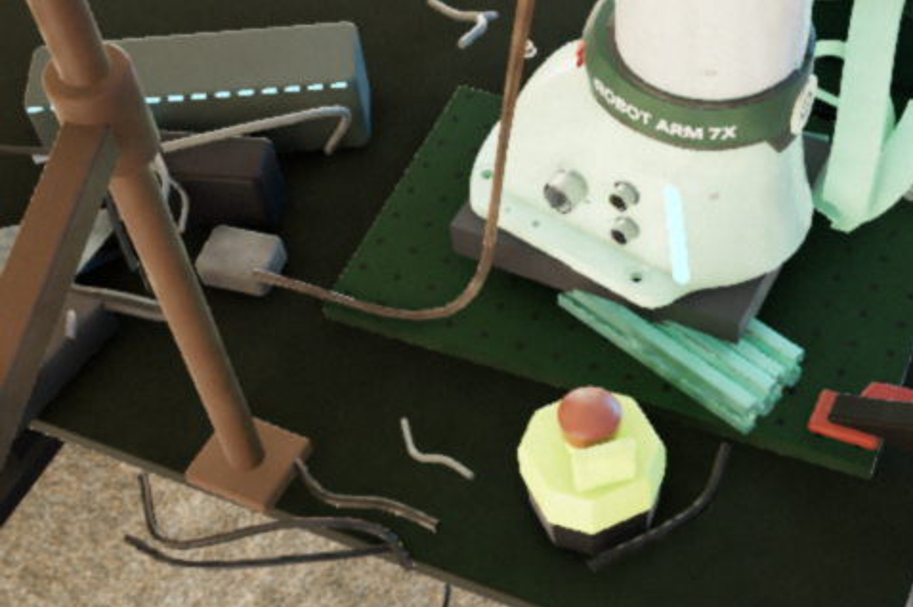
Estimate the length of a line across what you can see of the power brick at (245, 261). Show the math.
Actual size ≈ 5.4 cm
Endpoints: (200, 252), (280, 268)
Size in the image = √((280 − 200)² + (268 − 252)²) = 82 px
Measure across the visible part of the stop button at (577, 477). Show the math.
Actual size ≈ 8.6 cm
Endpoints: (530, 501), (658, 437)
Size in the image = √((658 − 530)² + (501 − 437)²) = 143 px
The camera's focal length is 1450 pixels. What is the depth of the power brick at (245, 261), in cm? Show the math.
Depth = focal length × actual size / size in the image = 1450 × 5.4 / 82 = 95.5 cm
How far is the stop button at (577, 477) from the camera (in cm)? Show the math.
Depth = focal length × actual size / size in the image = 1450 × 8.6 / 143 = 87.2 cm
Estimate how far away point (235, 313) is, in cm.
98.8
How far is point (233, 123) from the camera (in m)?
1.038
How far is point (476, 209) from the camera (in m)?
0.945
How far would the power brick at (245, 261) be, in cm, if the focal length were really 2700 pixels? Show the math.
Depth = focal length × actual size / size in the image = 2700 × 5.4 / 82 = 177.8 cm
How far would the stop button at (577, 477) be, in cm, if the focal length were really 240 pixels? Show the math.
Depth = focal length × actual size / size in the image = 240 × 8.6 / 143 = 14.4 cm
